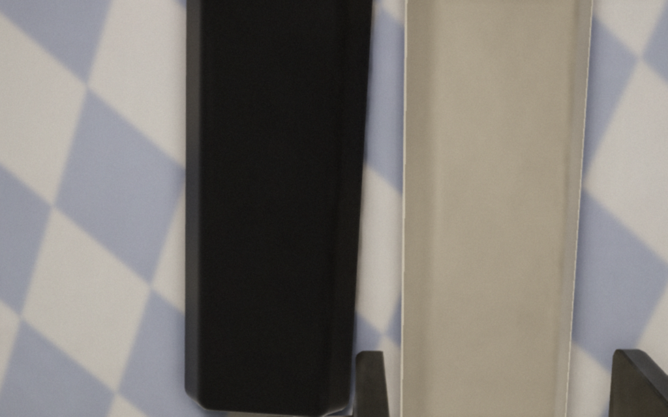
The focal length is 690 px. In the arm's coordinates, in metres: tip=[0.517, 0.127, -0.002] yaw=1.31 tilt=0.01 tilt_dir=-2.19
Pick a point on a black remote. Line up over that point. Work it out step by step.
Black remote: pixel (287, 182)
Going straight down, the gripper lands at: (487, 365)
Gap right in the image: about -0.048 m
Gap up in the image: about 0.047 m
Image right, in the arm's axes = (cos(yaw), sin(yaw)) = (cos(1.31), sin(1.31)) = (0.258, 0.966)
Image up, in the arm's axes = (-sin(yaw), cos(yaw)) = (-0.966, 0.258)
Move = gap right * image right + gap up * image up = -0.048 * (0.258, 0.966) + 0.047 * (-0.966, 0.258) = (-0.058, -0.034) m
New position = tip + move = (0.517, 0.127) + (-0.058, -0.034) = (0.459, 0.093) m
Length of the move = sqrt((-0.058)^2 + (-0.034)^2) = 0.067 m
Already lined up (within 0.02 m)? 0.067 >= 0.02, so no
